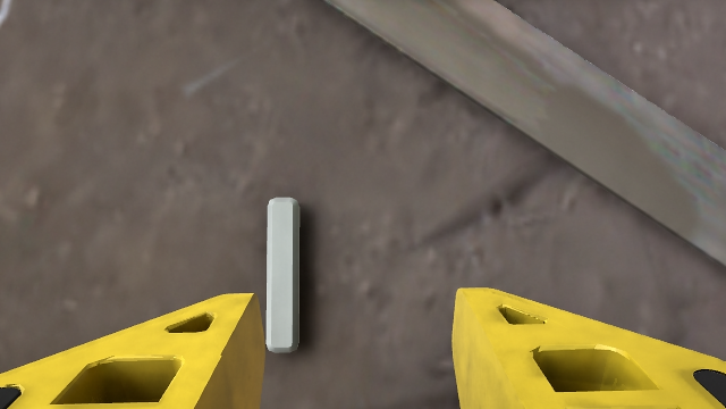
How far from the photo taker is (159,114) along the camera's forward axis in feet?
0.51

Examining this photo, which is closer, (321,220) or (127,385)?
(127,385)

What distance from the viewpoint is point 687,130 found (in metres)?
0.15

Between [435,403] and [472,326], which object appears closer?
[472,326]

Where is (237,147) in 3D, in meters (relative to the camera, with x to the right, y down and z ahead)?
(-0.030, -0.014, 0.153)

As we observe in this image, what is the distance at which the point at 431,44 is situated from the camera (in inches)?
6.07

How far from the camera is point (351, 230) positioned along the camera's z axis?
151mm

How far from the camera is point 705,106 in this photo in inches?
6.19

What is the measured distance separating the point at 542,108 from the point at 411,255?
47mm

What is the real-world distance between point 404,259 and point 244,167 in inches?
1.73

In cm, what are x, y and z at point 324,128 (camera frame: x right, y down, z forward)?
(-0.9, -1.8, 15.4)

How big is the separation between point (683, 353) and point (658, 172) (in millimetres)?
89

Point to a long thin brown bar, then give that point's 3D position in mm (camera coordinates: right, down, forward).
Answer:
[477, 41], at (28, -39, 155)

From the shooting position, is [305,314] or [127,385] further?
[305,314]

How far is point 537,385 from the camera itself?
0.07m

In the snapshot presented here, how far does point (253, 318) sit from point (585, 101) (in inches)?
3.96

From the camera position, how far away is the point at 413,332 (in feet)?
0.49

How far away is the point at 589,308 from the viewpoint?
5.90 inches

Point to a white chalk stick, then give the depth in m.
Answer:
(281,228), 0.145 m
